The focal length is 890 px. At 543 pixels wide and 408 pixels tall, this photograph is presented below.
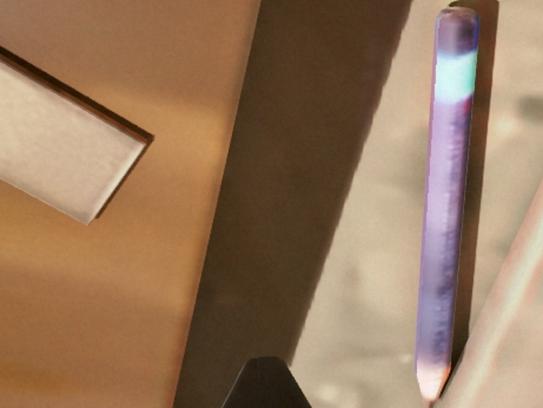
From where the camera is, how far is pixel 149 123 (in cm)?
13.7

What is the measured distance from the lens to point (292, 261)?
0.663 feet

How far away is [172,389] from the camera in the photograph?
0.17 m

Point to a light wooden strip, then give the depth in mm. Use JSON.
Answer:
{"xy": [74, 163], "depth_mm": 139}

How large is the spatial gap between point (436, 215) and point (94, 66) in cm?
8.5

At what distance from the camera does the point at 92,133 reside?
0.446ft

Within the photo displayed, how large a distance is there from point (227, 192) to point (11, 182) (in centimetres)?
6.2

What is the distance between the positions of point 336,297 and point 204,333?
3.2 cm

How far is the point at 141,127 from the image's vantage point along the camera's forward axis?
13.8cm

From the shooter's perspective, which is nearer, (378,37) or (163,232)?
(163,232)

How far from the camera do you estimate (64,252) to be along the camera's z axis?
0.15 meters

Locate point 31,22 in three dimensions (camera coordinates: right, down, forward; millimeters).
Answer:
(-35, -26, 129)

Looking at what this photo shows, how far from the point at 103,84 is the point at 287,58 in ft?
0.18

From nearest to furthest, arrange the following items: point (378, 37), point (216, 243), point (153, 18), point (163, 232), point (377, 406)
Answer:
point (153, 18) → point (163, 232) → point (378, 37) → point (216, 243) → point (377, 406)

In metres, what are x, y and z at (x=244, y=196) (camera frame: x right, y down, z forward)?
(-0.006, -0.002, 0.194)

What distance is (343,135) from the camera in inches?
7.36

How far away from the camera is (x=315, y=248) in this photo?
200mm

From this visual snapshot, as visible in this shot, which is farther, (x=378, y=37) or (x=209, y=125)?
(x=378, y=37)

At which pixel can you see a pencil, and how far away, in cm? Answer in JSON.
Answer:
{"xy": [448, 59], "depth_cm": 17.0}
